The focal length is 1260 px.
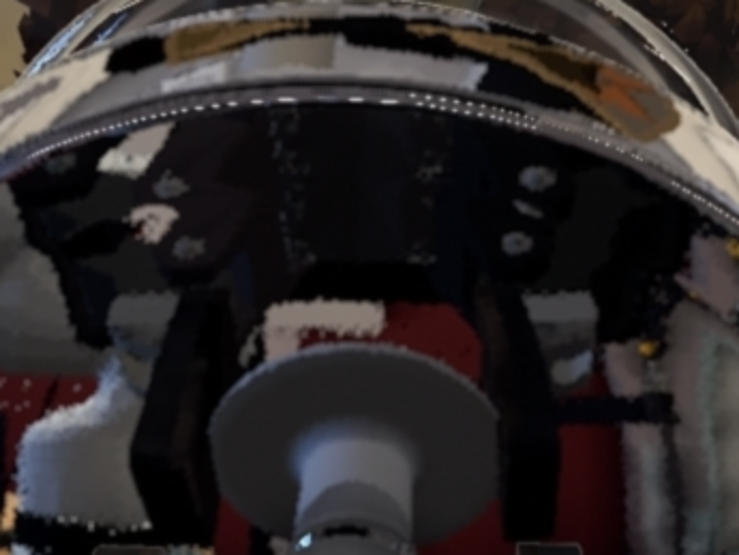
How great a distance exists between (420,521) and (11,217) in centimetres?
5.8

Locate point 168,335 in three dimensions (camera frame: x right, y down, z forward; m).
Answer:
(-0.021, 0.006, 0.133)

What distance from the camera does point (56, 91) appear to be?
12.7cm

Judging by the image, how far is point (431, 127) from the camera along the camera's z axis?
0.386ft

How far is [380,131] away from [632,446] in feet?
0.161

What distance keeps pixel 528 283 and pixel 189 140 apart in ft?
0.120

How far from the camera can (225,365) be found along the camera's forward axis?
135mm

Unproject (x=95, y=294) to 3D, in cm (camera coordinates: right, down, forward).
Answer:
(-2.8, 0.2, 13.1)

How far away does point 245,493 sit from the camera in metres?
0.146

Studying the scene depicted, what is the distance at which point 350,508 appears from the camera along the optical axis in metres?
0.147

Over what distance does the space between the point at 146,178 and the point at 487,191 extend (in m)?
0.033

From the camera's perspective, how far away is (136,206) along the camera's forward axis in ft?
0.409

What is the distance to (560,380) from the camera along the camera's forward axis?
0.135 metres

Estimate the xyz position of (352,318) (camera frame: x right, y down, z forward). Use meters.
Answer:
(-0.002, 0.004, 0.130)

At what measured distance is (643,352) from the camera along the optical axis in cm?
13.3

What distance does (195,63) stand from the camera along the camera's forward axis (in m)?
0.121

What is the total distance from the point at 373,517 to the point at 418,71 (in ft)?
0.184
